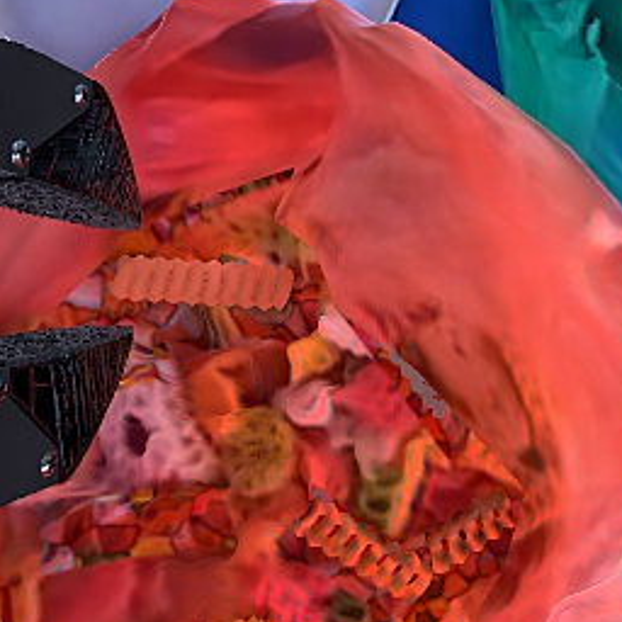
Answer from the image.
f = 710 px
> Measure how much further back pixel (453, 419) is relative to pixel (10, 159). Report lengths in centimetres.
Around 13.2 centimeters.
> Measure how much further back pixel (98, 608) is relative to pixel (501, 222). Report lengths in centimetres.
Around 7.4 centimeters.
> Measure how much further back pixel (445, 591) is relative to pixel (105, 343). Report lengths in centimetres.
Around 8.7 centimeters.
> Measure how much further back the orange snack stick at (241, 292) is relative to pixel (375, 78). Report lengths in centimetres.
Around 4.2 centimeters.
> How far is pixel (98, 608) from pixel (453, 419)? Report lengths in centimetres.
Around 12.7 centimeters.
